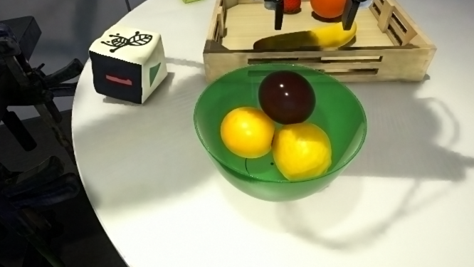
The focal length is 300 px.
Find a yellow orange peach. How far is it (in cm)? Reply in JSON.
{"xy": [258, 134], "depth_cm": 28.8}
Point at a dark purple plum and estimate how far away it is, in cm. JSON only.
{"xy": [287, 95], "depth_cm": 28.5}
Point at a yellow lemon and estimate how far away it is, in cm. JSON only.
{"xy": [292, 141], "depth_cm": 27.9}
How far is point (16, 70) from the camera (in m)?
0.483
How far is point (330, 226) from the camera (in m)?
0.269
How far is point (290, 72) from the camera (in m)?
0.298
